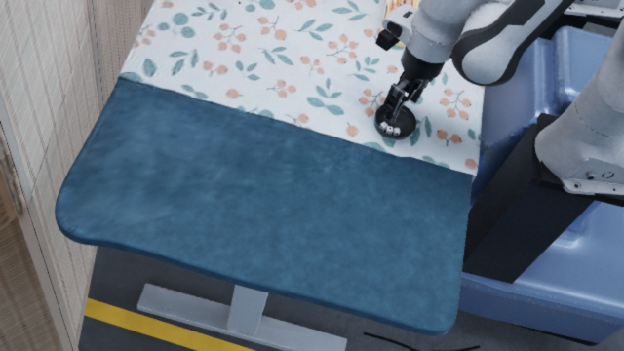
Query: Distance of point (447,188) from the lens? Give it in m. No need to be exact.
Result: 1.4
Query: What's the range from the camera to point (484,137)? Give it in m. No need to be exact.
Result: 1.7
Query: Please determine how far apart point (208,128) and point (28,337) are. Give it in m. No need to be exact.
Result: 0.6
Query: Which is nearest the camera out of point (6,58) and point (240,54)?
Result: point (6,58)
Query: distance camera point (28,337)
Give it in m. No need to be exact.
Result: 1.6
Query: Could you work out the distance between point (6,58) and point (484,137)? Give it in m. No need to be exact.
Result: 1.1
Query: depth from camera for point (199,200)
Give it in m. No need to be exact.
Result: 1.3
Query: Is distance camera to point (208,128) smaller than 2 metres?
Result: yes
